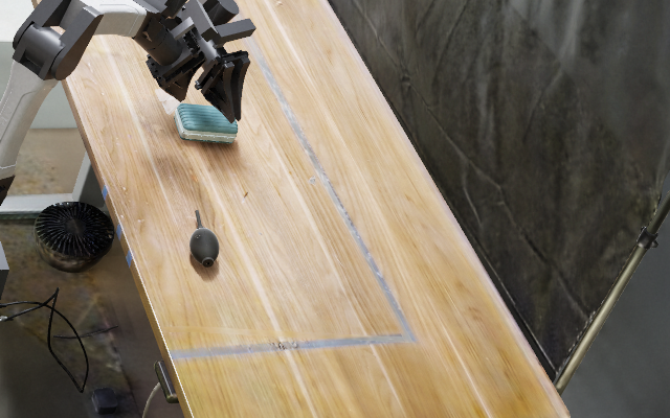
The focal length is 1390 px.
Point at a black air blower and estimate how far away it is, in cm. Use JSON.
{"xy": [201, 249], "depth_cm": 248.4}
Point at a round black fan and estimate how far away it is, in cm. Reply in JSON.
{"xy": [70, 238], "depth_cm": 358.5}
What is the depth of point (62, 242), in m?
3.607
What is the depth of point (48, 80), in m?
2.203
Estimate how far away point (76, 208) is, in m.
3.711
